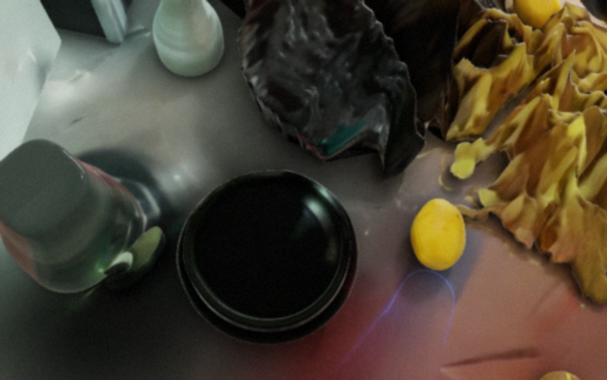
So how far away from us is the peeled yellow potato at pixel (442, 252) in this picture?
Maybe 69.6 centimetres.
depth of the pale green bottle at pixel (196, 23)
Somewhere near 74.1 centimetres.
I want to know how far the black round container at pixel (264, 224) is from the camera.
It's 66.2 centimetres away.
